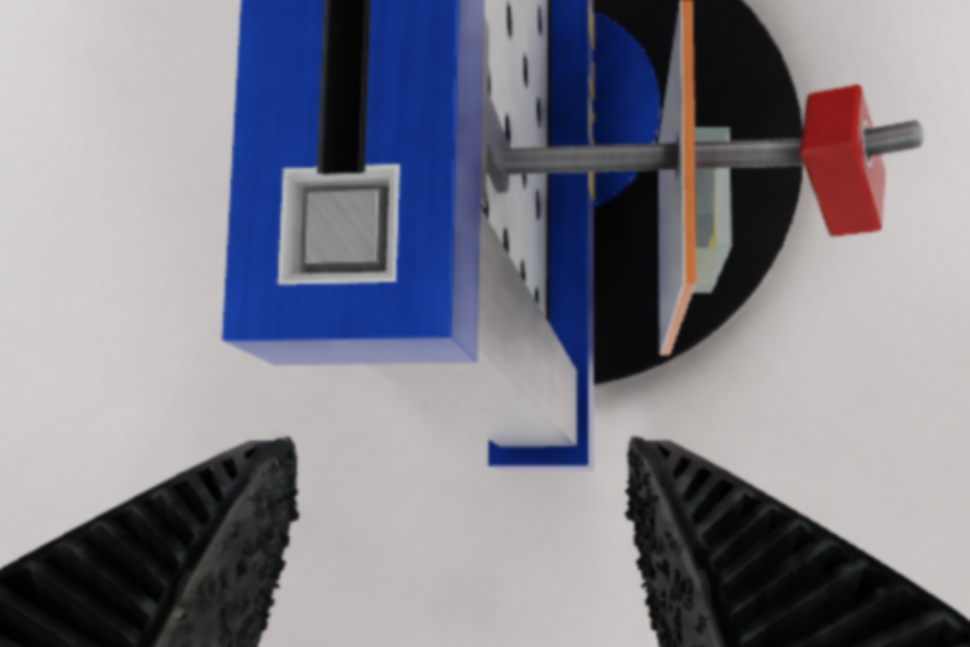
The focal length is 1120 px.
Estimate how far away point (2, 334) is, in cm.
38.2
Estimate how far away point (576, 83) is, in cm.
30.3
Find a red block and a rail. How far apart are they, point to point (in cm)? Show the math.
Red block: at (843, 187), depth ≈ 20.5 cm
Rail: at (402, 80), depth ≈ 12.6 cm
Offset across the image ≈ 7.1 cm
Depth offset = 20.5 - 12.6 = 7.9 cm
Distance = sqrt(offset across the image^2 + depth offset^2) = sqrt(7.1^2 + 7.9^2) = 10.6 cm
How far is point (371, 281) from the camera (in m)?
0.123
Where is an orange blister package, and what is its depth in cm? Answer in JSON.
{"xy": [683, 244], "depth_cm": 20.1}
